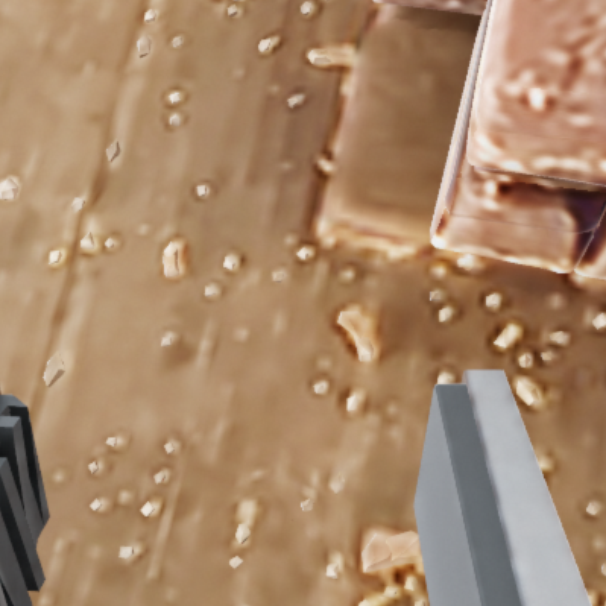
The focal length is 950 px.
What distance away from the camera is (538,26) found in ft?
0.528

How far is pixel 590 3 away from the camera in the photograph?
6.34 inches

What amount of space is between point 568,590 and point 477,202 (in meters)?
0.125

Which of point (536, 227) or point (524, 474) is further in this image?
point (536, 227)

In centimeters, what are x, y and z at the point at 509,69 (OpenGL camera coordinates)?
(3.4, 3.8, -15.9)

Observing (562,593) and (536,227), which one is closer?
(562,593)

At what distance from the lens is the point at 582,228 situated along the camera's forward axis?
0.189 meters

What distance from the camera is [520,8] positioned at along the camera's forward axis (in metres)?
0.163

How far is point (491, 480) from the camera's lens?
83 millimetres

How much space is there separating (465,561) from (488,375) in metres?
0.020

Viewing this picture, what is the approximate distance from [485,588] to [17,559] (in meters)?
0.044

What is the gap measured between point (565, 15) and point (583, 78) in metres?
0.013

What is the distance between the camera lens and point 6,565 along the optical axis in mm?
85

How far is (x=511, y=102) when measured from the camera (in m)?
0.160

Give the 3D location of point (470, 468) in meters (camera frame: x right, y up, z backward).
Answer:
(0.015, -0.015, -0.085)

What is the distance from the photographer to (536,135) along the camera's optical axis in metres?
0.166

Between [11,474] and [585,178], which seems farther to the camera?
[585,178]
